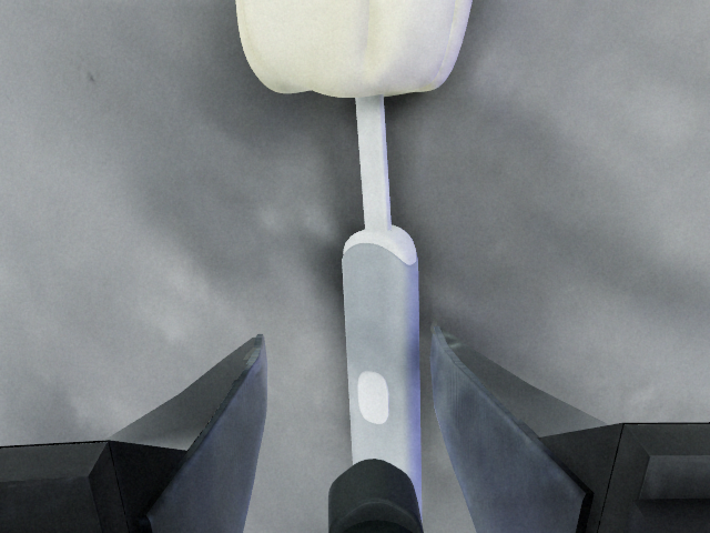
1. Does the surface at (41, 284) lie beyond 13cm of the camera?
yes
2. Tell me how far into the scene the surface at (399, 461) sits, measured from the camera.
Somewhere near 14cm.
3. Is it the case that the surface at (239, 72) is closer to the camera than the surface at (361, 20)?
no
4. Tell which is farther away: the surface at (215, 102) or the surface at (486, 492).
the surface at (215, 102)
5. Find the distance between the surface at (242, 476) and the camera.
It's 11cm away.
